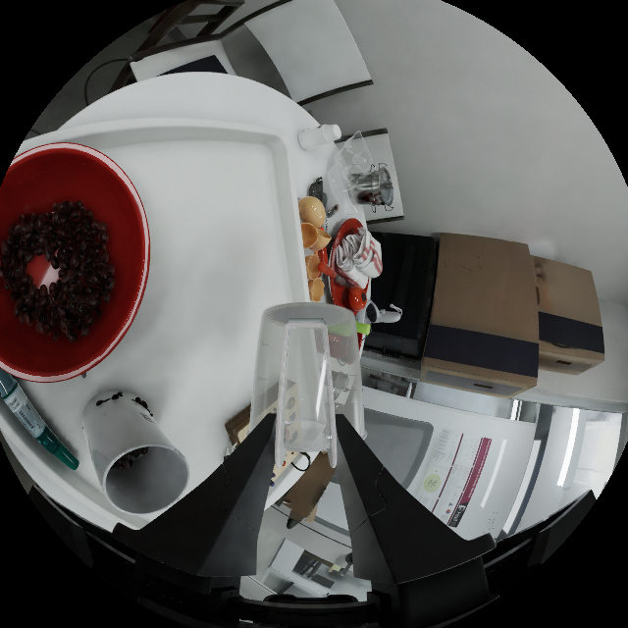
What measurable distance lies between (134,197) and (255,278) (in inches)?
8.25

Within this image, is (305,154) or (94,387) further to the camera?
(305,154)

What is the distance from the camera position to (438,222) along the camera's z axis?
1.09 metres

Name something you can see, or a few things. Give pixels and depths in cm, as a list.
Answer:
- steel pot (363, 192): 51.2 cm
- white chair (326, 53): 42.9 cm
- mug (119, 432): 11.5 cm
- clear jug (313, 367): 9.1 cm
- clear plastic container (347, 164): 46.1 cm
- striped towel (368, 252): 49.3 cm

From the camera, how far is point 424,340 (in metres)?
1.12

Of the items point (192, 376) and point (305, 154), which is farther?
point (305, 154)

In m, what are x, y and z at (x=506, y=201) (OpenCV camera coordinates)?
(0.918, -0.535, 0.750)

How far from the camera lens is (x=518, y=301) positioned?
77.0cm

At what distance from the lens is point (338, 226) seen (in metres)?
0.52

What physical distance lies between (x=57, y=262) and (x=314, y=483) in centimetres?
106.9

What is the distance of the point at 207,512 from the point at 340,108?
1.16 metres

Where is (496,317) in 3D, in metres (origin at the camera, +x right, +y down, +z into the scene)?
(0.788, 0.015, 0.797)

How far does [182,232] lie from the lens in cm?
21.2

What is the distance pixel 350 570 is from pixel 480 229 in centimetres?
206.7

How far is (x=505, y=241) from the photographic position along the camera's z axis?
36.01 inches

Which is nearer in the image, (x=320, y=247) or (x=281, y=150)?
(x=281, y=150)

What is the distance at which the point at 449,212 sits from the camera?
0.99m

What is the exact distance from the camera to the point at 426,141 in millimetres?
718
